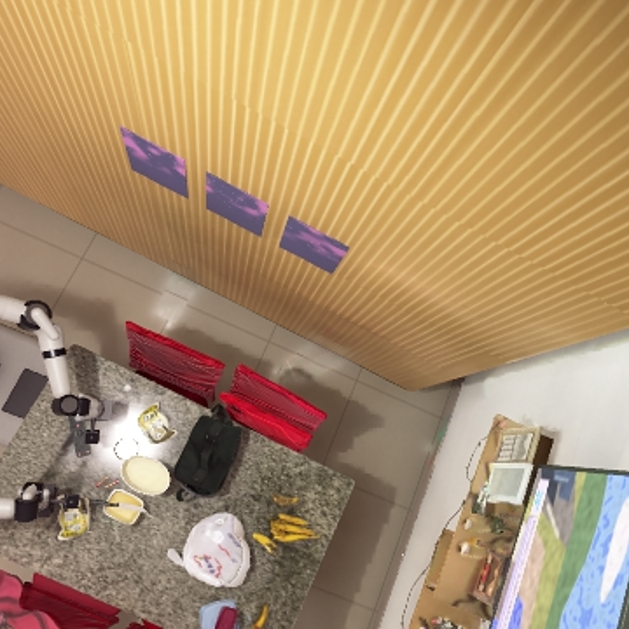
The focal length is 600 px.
Give me the depth of the white plastic shopping bag at [222, 542].
1) 206 cm 2) 115 cm
=> 1) 206 cm
Please work out how wide the white plastic shopping bag at [222, 542] is.
1) 16 cm 2) 25 cm
=> 2) 25 cm
Kindly provide the distance between the yellow game controller at [147, 420] and the white plastic shopping bag at [222, 542].
1) 188 cm 2) 51 cm 3) 98 cm
=> 2) 51 cm
camera to the yellow game controller at [147, 420] distance pls
1) 128 cm 2) 367 cm 3) 75 cm 4) 217 cm
=> 4) 217 cm
